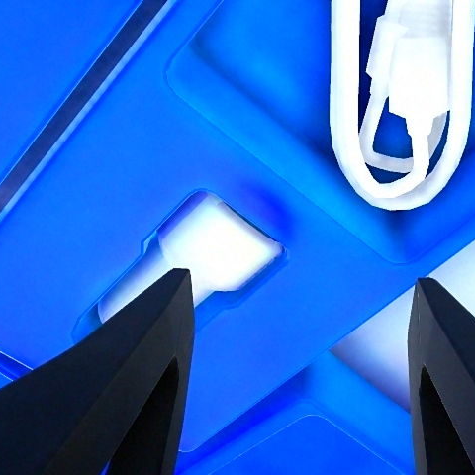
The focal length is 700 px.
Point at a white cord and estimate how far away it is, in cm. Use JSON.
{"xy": [431, 67], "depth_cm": 14.1}
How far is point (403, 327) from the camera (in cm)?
19.8
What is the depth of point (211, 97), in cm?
14.3
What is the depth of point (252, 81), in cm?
15.4
